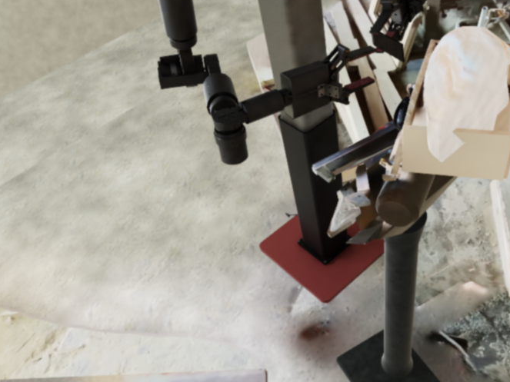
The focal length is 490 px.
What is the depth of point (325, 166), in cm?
110.4
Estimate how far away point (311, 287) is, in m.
2.166
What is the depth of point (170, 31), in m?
1.103
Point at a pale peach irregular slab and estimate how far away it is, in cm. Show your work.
Location: (453, 81)
Opposite edges: (423, 84), (506, 105)
Span in the image = √((506 - 423)² + (105 - 84)²) = 86 px
True span ≈ 14.4 cm
Depth = focal length · true span / span in the image = 490 · 14.4 / 86 = 82.0 cm
